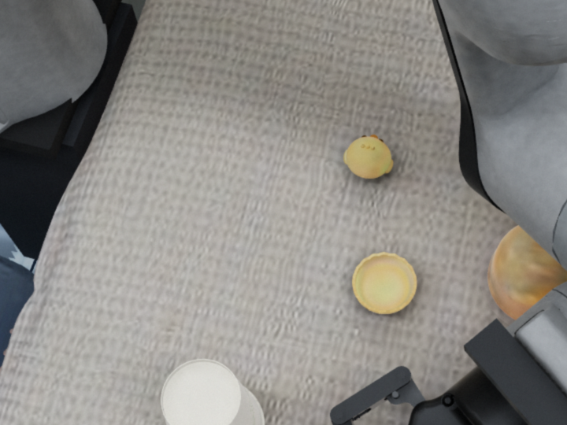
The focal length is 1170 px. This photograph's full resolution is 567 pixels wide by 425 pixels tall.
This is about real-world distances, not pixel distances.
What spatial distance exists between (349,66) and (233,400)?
0.319 metres

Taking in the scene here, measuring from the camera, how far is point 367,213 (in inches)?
35.37

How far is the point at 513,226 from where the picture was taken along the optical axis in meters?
0.886

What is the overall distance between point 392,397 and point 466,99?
0.200m

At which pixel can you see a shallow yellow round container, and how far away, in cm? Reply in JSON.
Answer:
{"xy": [390, 290], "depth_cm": 86.7}

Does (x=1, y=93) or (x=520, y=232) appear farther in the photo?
(x=1, y=93)

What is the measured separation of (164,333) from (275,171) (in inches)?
6.09

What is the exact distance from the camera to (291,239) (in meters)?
0.893

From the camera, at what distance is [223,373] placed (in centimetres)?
77.1

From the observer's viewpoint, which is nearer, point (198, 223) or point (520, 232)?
point (520, 232)

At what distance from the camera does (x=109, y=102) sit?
3.127 feet

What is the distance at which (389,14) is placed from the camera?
3.182ft

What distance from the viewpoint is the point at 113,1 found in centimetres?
97.5

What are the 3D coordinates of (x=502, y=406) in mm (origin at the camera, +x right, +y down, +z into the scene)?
(133, 118, 710)

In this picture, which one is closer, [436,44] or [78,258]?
[78,258]

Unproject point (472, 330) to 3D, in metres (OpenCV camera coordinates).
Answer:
(0.139, 0.087, 0.853)

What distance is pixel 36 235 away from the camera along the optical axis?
46.71 inches

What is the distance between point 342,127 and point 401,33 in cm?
10.0
